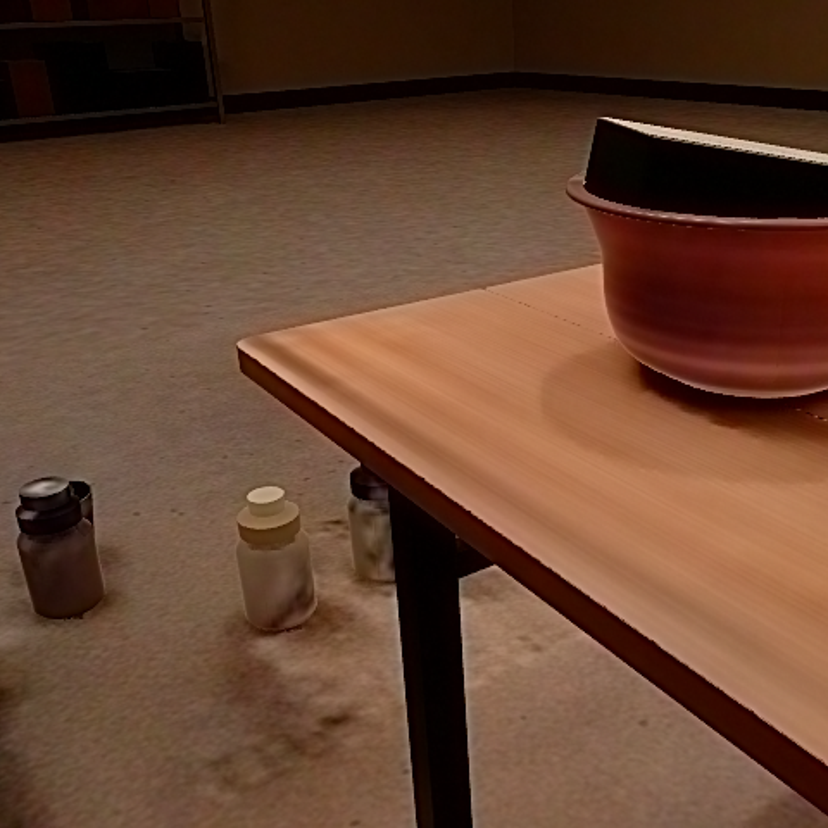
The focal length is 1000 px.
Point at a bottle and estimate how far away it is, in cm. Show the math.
Pixel: (282, 592)
Opposite edges: (263, 487), (284, 629)
Span in pixels = sqrt((284 - 263)**2 + (629 - 487)**2) = 144 px
Actual span ~ 14.9 cm
Depth = focal length * actual span / span in pixels = 1000 * 14.9 / 144 = 103.5 cm
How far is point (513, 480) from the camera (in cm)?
34.0
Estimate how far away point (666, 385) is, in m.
0.419
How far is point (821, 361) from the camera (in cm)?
37.1
